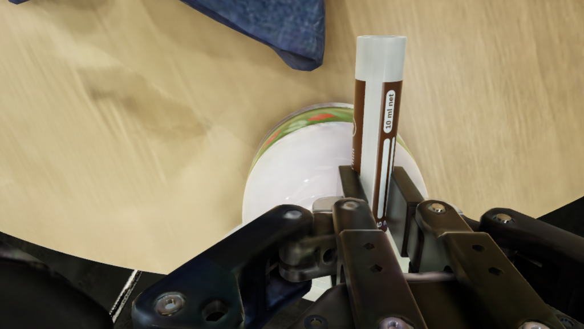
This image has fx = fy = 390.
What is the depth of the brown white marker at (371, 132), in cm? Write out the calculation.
Physical span ≈ 1.7 cm
Opposite edges: (352, 130), (397, 135)
Apparent span = √((397 - 352)² + (135 - 130)²) = 45 px
Depth = focal length × physical span / apparent span = 390 × 1.7 / 45 = 14.7 cm
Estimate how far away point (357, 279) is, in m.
0.083
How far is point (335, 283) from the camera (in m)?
0.124
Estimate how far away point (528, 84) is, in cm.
26.2
